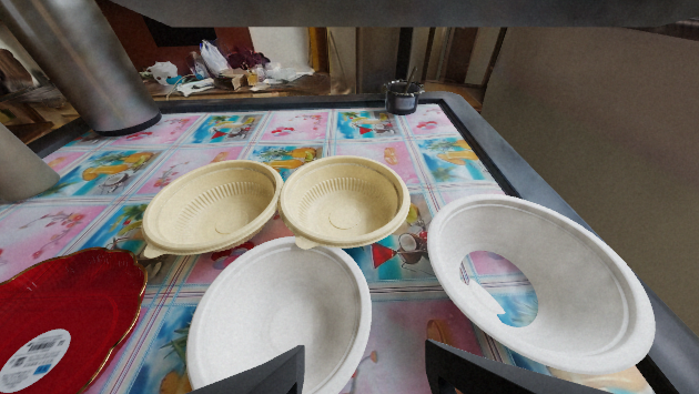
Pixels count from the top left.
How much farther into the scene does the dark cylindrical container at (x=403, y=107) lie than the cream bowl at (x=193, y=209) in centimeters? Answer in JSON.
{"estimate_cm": 20.9}
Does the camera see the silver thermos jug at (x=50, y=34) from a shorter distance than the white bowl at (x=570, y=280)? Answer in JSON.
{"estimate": false}
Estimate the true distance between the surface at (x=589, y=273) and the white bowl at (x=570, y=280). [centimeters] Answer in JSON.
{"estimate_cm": 1.6}
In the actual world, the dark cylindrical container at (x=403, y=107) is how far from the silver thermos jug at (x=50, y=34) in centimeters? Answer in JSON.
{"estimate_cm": 61.2}
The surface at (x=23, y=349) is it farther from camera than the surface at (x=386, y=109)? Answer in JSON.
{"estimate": false}
